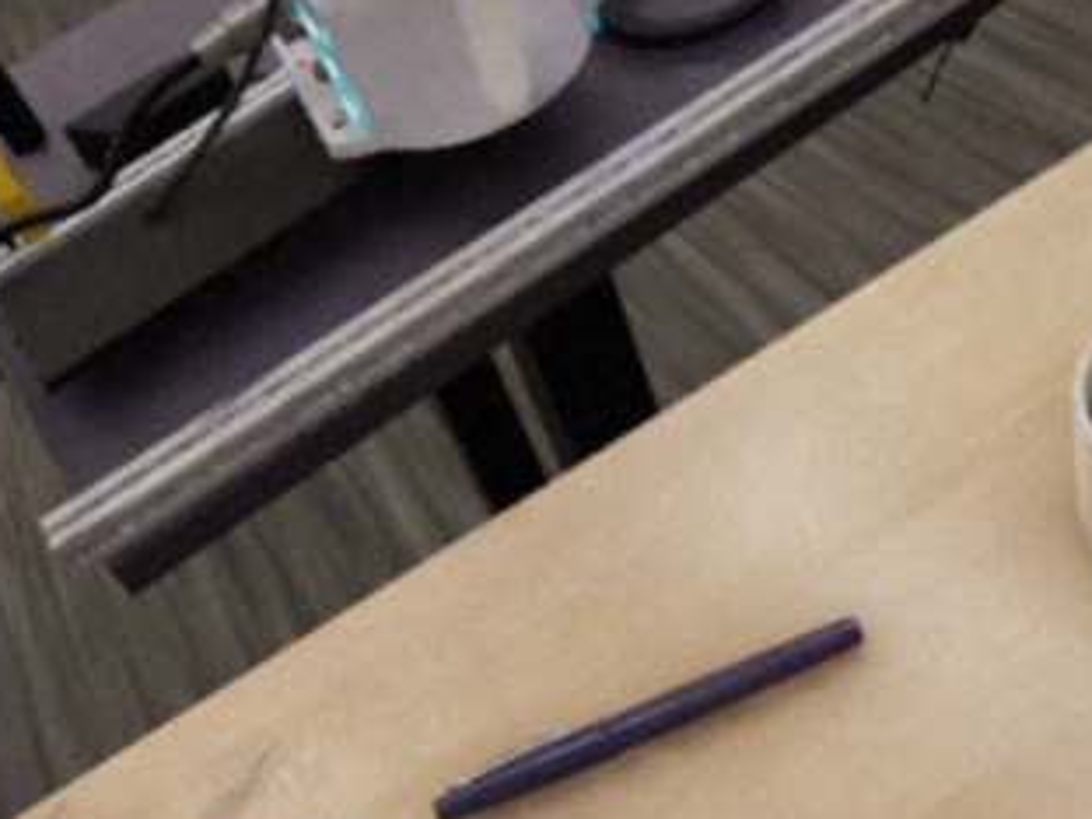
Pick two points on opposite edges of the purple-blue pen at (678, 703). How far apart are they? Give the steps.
Real size ~ 14.2 cm
Edges: (434, 808), (860, 626)
Apparent size = sqrt((860 - 434)**2 + (808 - 626)**2) = 463 px
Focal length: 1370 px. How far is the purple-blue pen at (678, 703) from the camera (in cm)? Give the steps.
Distance = focal length * real size / apparent size = 1370 * 14.2 / 463 = 42.0 cm
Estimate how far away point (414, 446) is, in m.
2.037
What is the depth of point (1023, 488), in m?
0.442
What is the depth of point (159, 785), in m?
0.480
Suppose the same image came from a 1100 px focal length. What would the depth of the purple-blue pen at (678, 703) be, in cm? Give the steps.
Distance = focal length * real size / apparent size = 1100 * 14.2 / 463 = 33.7 cm
